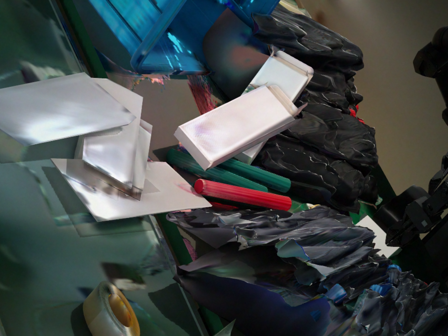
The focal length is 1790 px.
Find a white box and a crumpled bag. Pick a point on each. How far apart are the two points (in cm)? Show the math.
White box: pixel (197, 135), depth ≈ 448.1 cm
Crumpled bag: pixel (327, 235), depth ≈ 429.0 cm
Gap in the image plane ≈ 40.2 cm
Depth gap = 448.1 - 429.0 = 19.1 cm
Distance = sqrt(gap in the image plane^2 + depth gap^2) = sqrt(40.2^2 + 19.1^2) = 44.5 cm
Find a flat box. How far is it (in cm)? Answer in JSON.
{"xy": [67, 113], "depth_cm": 425.4}
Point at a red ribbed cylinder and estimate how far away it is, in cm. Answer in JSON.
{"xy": [250, 198], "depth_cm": 450.6}
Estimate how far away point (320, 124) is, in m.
4.77
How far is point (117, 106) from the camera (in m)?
4.38
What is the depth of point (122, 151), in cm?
429.1
